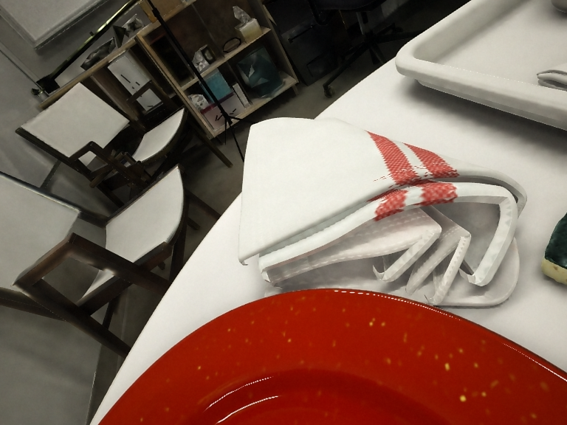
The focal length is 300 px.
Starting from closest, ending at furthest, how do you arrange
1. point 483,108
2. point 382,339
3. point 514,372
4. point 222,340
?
point 514,372
point 382,339
point 222,340
point 483,108

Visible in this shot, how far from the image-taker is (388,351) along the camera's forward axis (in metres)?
0.124

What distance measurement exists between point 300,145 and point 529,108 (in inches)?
5.23

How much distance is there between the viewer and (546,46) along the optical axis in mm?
216

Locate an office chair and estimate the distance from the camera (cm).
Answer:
(368, 7), 149.9 cm

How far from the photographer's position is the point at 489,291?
0.133 metres

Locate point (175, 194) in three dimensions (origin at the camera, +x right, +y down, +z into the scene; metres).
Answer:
(-0.391, -0.065, 1.090)

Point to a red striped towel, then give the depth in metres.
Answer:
(376,215), 0.137 metres

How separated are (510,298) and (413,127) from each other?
0.146 meters

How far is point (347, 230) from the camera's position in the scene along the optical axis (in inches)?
5.62

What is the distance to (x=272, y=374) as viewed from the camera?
14.5 centimetres

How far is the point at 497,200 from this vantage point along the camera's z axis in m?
0.125

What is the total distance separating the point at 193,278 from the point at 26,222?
1138mm

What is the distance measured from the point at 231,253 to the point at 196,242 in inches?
54.84

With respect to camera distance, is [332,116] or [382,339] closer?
[382,339]

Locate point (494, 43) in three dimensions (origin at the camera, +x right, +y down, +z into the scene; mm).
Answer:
(172, -138, 246)

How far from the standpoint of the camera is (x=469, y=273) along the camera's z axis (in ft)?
0.465

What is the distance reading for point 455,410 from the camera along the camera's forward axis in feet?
0.342

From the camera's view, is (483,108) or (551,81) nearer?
(551,81)
